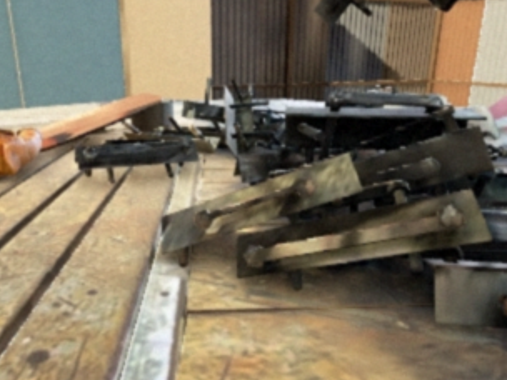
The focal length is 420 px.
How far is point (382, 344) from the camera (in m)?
0.223
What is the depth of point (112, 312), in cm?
25.1
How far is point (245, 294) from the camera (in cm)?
27.0
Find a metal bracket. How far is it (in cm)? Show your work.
Location: (424, 227)
Edges: (237, 253), (481, 213)
Apparent span = √((481 - 237)² + (253 - 213)²) = 247 px
True span ≈ 14.9 cm
Distance = focal length · true span / apparent span = 420 · 14.9 / 247 = 25.3 cm
